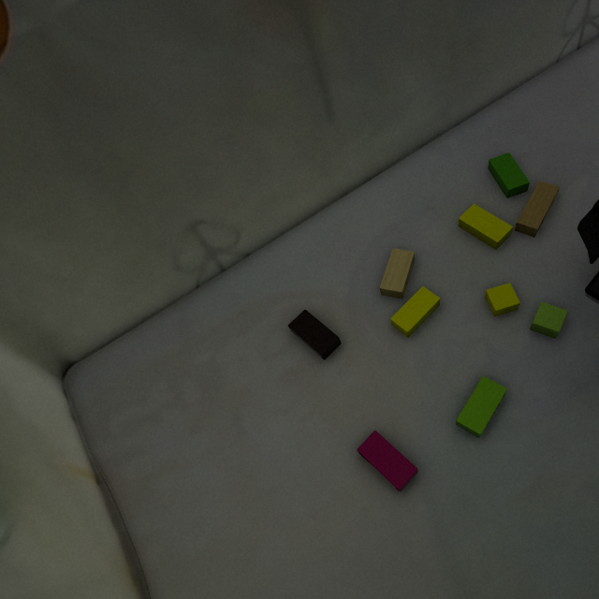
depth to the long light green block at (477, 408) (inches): 16
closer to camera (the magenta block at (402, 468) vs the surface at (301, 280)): magenta block at (402, 468)
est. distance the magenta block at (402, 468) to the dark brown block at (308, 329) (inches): 7
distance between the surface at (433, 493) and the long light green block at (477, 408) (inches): 4
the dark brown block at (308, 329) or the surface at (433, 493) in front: surface at (433, 493)
